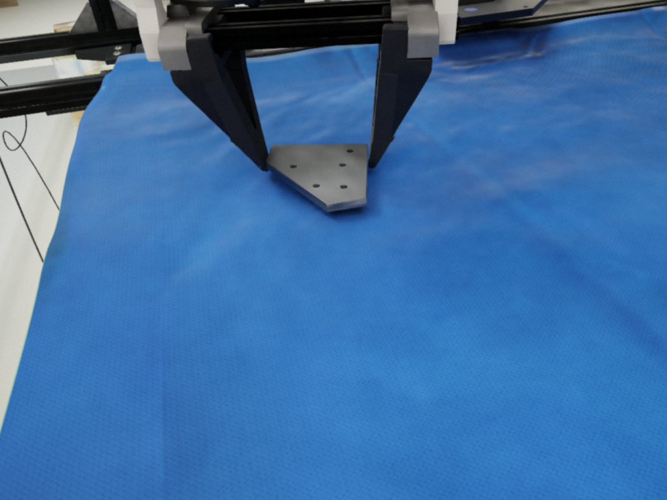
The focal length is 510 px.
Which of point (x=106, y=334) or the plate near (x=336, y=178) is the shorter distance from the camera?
point (x=106, y=334)

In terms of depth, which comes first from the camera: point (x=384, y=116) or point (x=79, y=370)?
point (x=79, y=370)

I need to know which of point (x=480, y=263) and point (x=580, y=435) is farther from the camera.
point (x=480, y=263)

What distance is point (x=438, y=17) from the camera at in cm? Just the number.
22.8

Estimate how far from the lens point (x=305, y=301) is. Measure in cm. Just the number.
22.5

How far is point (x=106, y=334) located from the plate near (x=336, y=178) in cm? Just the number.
14.0

